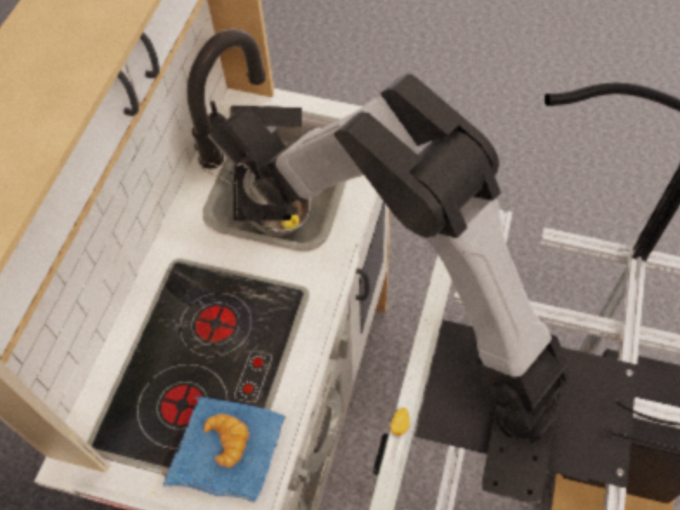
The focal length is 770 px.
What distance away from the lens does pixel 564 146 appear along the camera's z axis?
6.445ft

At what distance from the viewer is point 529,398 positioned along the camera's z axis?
790 millimetres

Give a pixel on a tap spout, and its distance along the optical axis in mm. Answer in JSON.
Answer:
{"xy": [252, 58], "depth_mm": 1090}

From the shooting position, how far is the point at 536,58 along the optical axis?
6.991ft

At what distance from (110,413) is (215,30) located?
55.4 centimetres

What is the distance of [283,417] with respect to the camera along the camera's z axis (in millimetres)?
934

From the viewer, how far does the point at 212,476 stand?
89.8 cm

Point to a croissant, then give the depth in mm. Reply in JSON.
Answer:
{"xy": [238, 436], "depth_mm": 903}

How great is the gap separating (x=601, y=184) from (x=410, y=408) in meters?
1.172

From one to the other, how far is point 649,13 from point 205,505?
77.61 inches

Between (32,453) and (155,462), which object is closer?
(155,462)

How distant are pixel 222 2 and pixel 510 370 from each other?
0.648 m

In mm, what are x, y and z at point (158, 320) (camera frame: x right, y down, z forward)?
(-233, 84, 1017)

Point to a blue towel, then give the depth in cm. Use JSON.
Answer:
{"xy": [212, 477], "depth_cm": 89.7}

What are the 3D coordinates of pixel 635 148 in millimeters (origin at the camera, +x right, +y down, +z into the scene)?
(771, -278, 1955)

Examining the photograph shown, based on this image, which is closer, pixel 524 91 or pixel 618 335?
pixel 618 335

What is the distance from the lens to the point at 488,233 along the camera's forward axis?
0.701m

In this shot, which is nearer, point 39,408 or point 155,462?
point 39,408

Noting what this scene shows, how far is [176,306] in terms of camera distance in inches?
40.42

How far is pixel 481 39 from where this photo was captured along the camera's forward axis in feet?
7.134
